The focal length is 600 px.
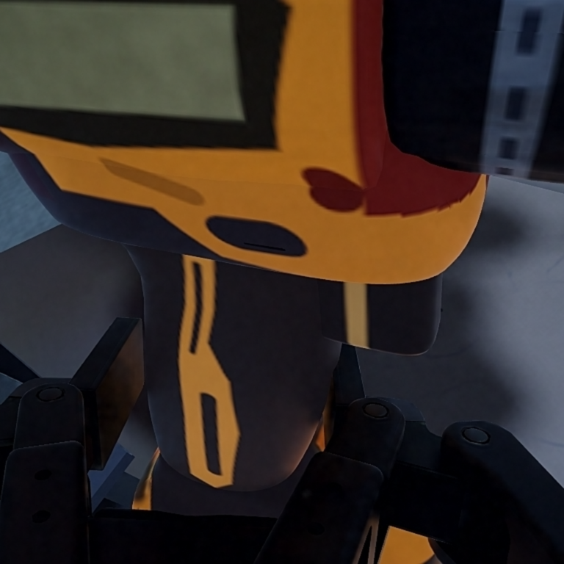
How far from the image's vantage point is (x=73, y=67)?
0.076m

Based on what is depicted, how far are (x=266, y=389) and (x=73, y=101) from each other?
2.83 inches

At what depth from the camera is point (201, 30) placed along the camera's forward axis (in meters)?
0.066

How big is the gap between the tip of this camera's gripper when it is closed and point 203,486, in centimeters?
4.0

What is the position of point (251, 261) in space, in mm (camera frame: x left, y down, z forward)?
(5, -4, 101)

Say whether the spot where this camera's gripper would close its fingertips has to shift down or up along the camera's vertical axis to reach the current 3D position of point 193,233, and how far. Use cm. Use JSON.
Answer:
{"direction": "up", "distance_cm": 2.8}

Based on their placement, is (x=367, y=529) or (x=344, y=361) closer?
(x=367, y=529)

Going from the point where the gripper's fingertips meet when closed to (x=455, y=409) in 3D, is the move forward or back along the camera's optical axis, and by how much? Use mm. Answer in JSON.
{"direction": "forward", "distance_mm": 214}

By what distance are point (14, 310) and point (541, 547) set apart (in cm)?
185.3

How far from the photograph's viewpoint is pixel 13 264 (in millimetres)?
1856

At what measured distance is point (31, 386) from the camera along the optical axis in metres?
0.130

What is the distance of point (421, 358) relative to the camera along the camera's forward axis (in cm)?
40.6

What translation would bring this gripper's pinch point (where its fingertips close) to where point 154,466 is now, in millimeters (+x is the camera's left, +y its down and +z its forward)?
(27, 38, 19)

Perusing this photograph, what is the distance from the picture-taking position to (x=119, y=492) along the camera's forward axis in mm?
578

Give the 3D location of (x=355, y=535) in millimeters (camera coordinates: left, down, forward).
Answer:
(-10, 35, 82)

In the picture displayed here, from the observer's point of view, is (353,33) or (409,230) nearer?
(353,33)

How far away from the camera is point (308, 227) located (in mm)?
87

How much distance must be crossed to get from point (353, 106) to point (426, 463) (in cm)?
7.3

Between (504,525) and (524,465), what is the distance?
0.049 ft

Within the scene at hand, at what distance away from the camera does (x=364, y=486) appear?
9.0 centimetres

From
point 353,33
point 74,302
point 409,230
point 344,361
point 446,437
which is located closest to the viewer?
point 353,33

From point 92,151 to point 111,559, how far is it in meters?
0.059

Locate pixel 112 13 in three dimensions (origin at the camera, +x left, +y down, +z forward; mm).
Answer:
(19, -31, 68)

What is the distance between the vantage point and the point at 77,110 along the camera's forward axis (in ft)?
0.266

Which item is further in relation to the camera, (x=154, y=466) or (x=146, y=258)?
(x=154, y=466)

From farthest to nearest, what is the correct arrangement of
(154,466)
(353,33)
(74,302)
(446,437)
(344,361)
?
(74,302) > (154,466) > (344,361) > (446,437) > (353,33)

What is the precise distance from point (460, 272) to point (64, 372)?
1359mm
